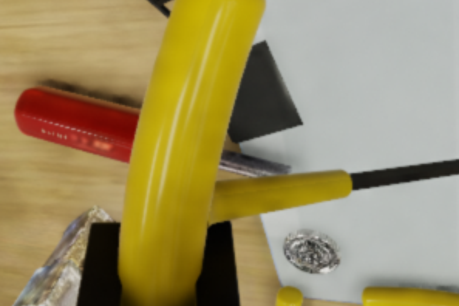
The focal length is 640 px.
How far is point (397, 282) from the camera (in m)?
0.35
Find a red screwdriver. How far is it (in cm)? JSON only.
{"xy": [42, 118], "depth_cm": 34.6}
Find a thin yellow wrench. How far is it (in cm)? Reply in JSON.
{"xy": [402, 303], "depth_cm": 34.5}
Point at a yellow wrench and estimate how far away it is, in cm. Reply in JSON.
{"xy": [153, 295], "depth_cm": 10.6}
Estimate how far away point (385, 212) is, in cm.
33.0
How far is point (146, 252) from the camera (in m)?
0.10
